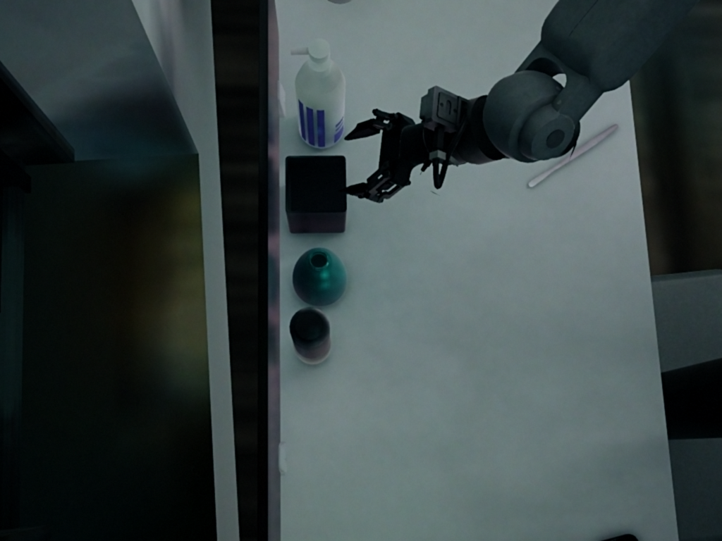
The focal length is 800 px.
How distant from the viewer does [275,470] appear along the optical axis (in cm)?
103.8

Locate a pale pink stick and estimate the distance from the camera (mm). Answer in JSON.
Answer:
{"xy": [578, 152], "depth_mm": 1282}

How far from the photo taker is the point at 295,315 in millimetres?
1023

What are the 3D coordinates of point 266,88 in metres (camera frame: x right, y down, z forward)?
(-0.120, -0.233, 1.027)

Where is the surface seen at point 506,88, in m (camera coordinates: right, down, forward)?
(0.153, -0.191, 0.841)

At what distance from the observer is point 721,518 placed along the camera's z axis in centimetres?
164.6

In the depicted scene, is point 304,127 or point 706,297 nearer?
point 304,127

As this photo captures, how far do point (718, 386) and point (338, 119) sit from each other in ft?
2.318

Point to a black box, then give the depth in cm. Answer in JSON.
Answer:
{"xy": [307, 182], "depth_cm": 125.8}

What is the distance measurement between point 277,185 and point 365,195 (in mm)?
210

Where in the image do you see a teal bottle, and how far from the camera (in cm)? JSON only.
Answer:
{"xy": [321, 280], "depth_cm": 111.7}

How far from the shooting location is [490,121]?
0.854m

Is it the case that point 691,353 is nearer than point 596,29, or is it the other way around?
point 596,29

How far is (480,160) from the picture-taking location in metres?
0.907

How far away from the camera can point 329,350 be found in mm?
1163

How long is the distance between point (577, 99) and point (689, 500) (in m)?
1.149

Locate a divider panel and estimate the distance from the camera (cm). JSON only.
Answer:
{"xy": [271, 268], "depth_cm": 103.7}

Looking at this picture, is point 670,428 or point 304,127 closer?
point 304,127

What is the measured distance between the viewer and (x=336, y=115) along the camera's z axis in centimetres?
117.1

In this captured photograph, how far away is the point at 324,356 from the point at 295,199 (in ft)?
0.847

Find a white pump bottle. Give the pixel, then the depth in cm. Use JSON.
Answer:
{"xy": [319, 108], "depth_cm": 112.5}

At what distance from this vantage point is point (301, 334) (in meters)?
1.008

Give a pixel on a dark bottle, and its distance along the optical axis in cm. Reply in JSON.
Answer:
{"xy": [307, 325], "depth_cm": 100.9}
